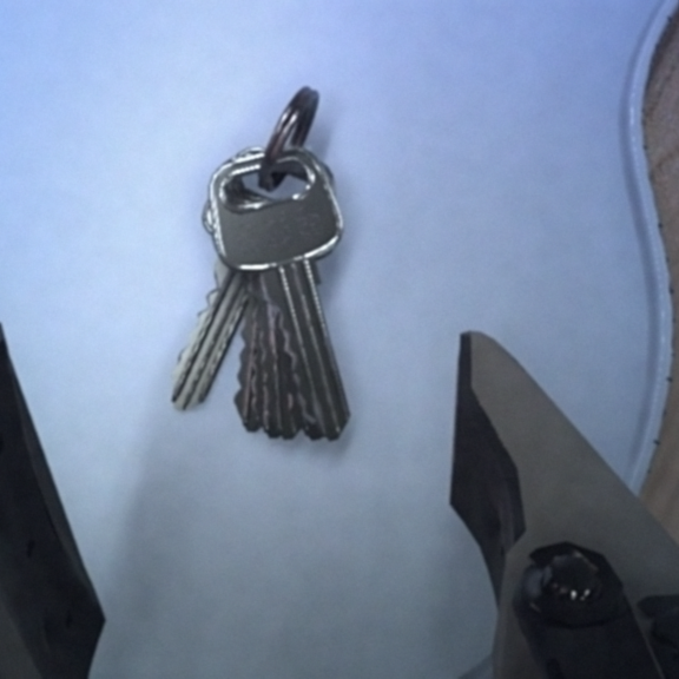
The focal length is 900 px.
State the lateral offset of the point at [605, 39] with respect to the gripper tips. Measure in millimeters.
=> 74 mm right.
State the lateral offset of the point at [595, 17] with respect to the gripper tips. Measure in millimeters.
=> 72 mm right.
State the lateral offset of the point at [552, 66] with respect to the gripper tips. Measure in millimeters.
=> 63 mm right.
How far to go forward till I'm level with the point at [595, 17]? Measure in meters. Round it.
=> 0.07 m.
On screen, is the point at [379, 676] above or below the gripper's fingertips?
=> Below.
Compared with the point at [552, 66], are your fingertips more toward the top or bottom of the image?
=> Bottom.
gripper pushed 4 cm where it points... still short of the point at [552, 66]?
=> Yes.
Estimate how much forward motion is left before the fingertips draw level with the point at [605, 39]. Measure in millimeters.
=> 70 mm.
